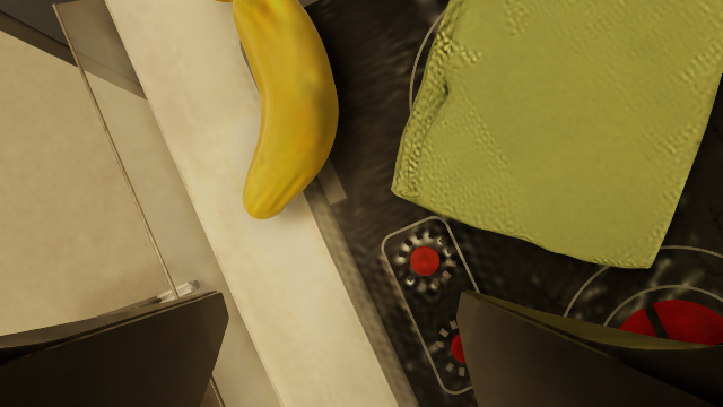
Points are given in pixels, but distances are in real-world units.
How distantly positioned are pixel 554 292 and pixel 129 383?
0.149 m

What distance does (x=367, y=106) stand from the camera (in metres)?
0.177

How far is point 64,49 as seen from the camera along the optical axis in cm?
39.1

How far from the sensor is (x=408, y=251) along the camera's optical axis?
174 millimetres

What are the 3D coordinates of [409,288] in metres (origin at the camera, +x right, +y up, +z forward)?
(0.019, -0.034, 0.174)

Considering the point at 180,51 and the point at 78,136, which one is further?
the point at 78,136

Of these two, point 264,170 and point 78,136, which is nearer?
point 264,170

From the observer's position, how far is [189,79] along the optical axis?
18.7 centimetres

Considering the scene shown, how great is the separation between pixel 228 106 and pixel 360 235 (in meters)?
0.079

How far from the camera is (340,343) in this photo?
179 millimetres

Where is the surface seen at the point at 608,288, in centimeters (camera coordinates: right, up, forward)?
(9.6, -3.3, 16.9)

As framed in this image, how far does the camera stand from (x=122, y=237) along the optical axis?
0.893 metres

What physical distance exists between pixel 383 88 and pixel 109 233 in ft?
2.947

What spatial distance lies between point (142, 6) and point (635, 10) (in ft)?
0.659

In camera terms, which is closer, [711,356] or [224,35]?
[711,356]

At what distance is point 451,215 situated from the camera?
6.63 inches

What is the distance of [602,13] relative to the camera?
16.6 centimetres

